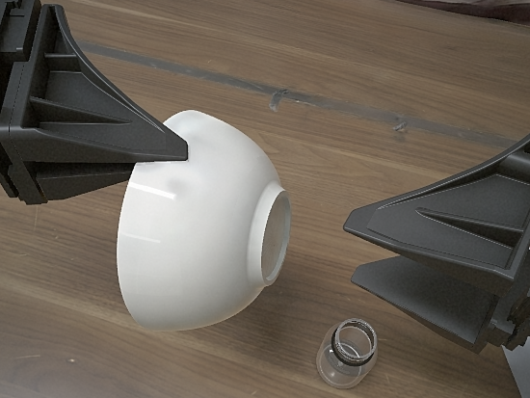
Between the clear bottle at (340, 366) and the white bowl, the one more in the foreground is the white bowl.
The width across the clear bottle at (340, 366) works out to 4.6 cm.
